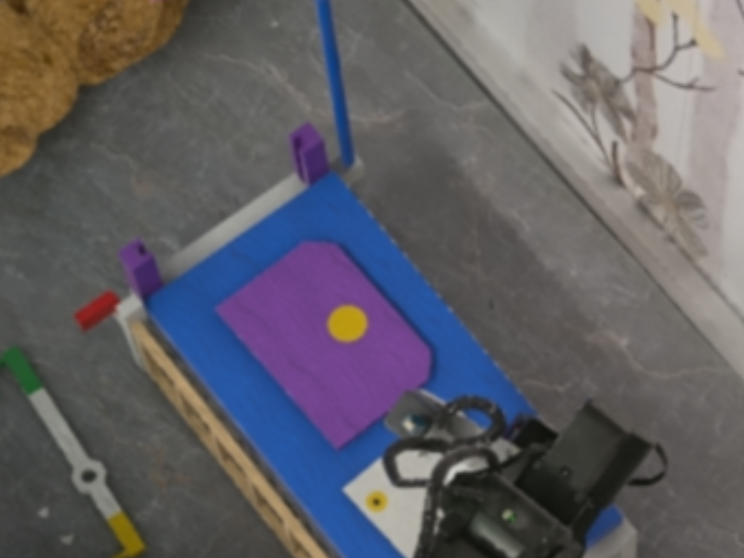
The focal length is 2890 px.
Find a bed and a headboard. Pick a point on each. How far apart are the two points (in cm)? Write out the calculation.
Bed: pixel (165, 324), depth ~ 223.1 cm
Headboard: pixel (330, 348), depth ~ 221.9 cm
Offset in the image plane ~ 13.0 cm
Depth offset = 223.1 - 221.9 = 1.2 cm
Total distance = sqrt(offset in the image plane**2 + depth offset**2) = sqrt(13.0**2 + 1.2**2) = 13.1 cm
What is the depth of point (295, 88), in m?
2.420
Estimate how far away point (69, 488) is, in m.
2.287
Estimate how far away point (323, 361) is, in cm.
221.5
